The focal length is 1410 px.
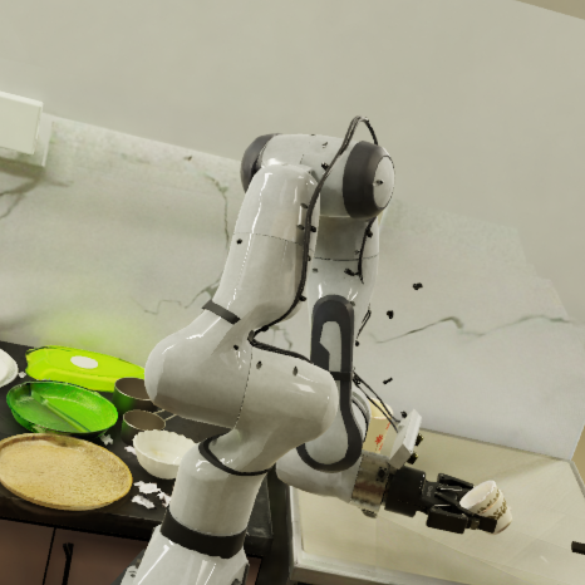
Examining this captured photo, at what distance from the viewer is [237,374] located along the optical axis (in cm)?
179.6

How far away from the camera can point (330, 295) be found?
2018mm

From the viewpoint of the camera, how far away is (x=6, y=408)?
2380 mm

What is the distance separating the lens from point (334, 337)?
2.010 m

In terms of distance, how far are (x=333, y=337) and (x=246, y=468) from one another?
10.69 inches

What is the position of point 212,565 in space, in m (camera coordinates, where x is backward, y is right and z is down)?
(-1.864, -0.107, 0.365)

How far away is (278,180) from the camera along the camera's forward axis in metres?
1.844

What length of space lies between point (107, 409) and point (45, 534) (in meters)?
0.332

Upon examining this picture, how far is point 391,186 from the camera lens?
6.308 feet

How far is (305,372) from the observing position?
182.3 cm

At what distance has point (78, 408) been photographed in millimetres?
2442

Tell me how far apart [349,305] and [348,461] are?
227mm

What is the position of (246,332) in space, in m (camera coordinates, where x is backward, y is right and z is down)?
(-1.817, -0.059, 0.051)

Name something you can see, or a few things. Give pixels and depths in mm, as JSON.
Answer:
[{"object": "beige platter", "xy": [57, 482], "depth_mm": 2188}, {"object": "round green plate", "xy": [80, 408], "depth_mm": 2444}]

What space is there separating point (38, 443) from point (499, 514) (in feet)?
2.467
